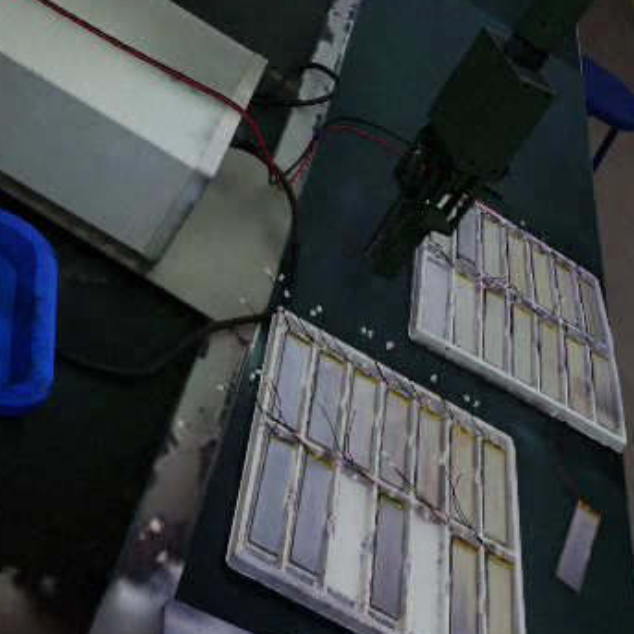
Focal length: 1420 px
In the comparison between the spot at (474, 302) and the spot at (174, 331), the closer to the camera is the spot at (174, 331).
Weighing the white plastic cell tray near (431, 263) against the beige battery tester near (84, 119) for camera distance, the nearer is the beige battery tester.
Looking through the camera, the spot at (61, 76) is about 111.9cm away.
In the depth comparison of the spot at (498, 150) and the spot at (392, 315), the closer one is the spot at (498, 150).
The straight-line distance between the spot at (392, 315) and the beige battery tester near (84, 119) is 38.5cm.
The distance between the lens and the spot at (409, 592) is 102.3cm.
The camera depth at the spot at (152, 368) is 109.1cm.
From the spot at (152, 368) to the white plastic cell tray near (431, 263) it is 44.6cm.
